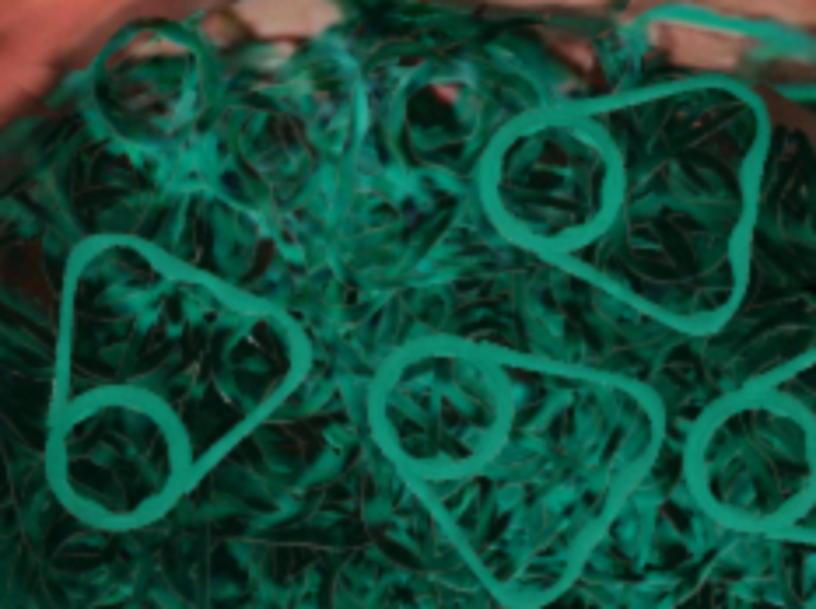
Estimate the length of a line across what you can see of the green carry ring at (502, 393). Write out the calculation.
Physical size: about 6.2 cm
Edges: (382, 365), (612, 519)
Apparent size = sqrt((612 - 382)^2 + (519 - 365)^2) = 277 px
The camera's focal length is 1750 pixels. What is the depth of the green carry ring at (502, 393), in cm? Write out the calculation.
Depth = focal length * physical size / apparent size = 1750 * 6.2 / 277 = 39.2 cm
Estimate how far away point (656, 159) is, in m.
0.394
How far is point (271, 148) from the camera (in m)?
0.427
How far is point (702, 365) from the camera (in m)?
0.395
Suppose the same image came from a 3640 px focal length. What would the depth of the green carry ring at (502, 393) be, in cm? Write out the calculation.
Depth = focal length * physical size / apparent size = 3640 * 6.2 / 277 = 81.5 cm
